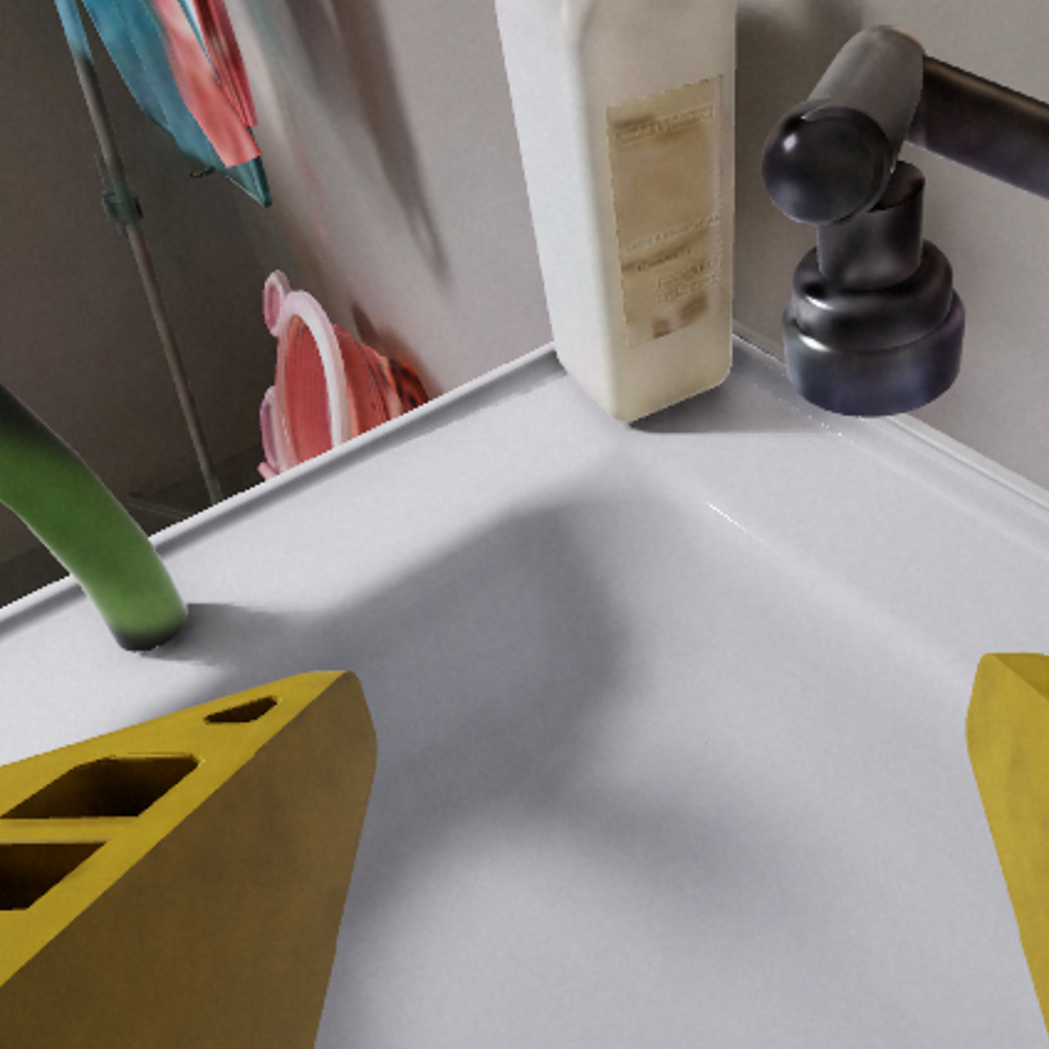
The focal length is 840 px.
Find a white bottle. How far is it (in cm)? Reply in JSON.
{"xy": [642, 65], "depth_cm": 34.0}
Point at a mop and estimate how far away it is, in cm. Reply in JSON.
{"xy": [119, 204], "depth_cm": 108.2}
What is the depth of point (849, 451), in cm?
44.5
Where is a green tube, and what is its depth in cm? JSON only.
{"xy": [105, 557], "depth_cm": 34.3}
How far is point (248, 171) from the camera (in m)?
0.945
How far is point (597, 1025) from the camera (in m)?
0.373
